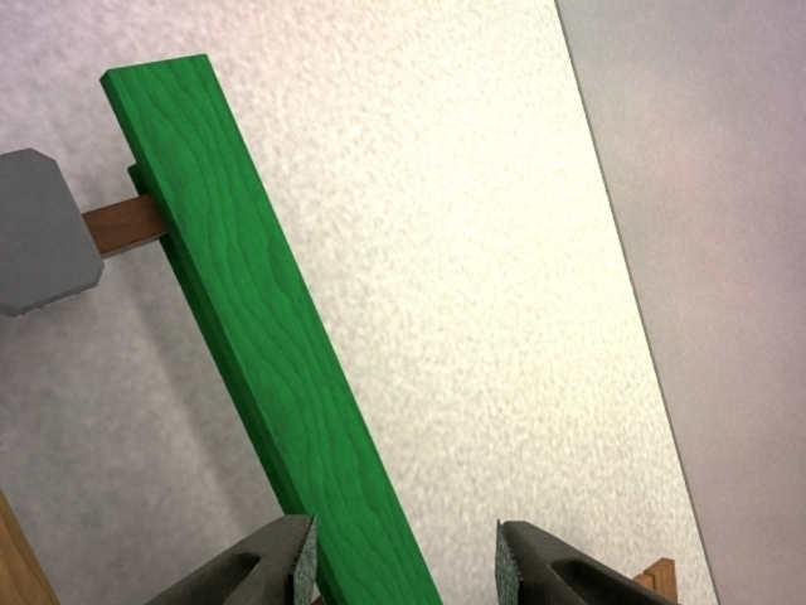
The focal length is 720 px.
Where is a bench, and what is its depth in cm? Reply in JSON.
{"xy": [253, 269], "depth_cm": 18.2}
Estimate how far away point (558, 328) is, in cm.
36.1
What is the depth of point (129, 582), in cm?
20.6
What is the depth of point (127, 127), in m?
0.17
